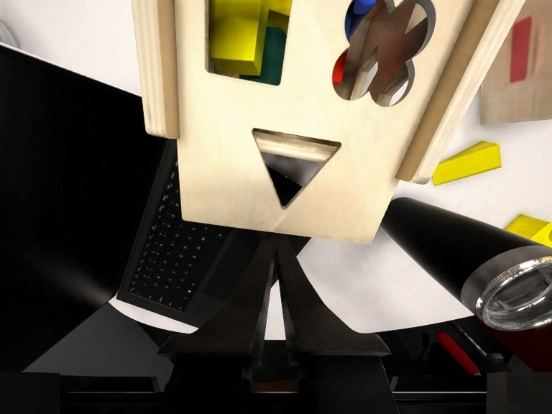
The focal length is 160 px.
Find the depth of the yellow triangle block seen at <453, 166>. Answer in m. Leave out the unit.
0.209
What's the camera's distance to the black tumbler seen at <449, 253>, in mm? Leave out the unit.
140
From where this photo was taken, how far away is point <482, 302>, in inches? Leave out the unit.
4.6
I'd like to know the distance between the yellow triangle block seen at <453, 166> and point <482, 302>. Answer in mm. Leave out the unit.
173
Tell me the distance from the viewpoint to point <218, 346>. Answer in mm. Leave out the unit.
48
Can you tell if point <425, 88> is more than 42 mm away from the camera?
yes
